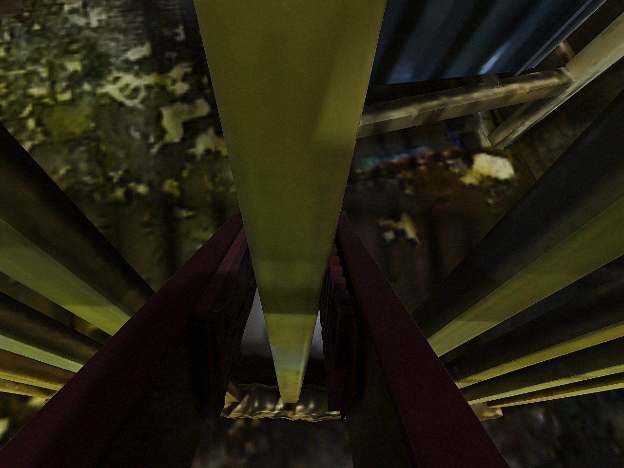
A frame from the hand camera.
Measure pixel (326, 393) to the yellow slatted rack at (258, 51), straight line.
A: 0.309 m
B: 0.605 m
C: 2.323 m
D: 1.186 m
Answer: A
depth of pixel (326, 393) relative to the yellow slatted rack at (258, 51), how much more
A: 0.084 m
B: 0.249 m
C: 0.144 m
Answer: B
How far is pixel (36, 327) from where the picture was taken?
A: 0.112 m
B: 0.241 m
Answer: A
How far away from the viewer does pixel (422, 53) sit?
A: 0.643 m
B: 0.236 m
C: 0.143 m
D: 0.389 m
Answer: B
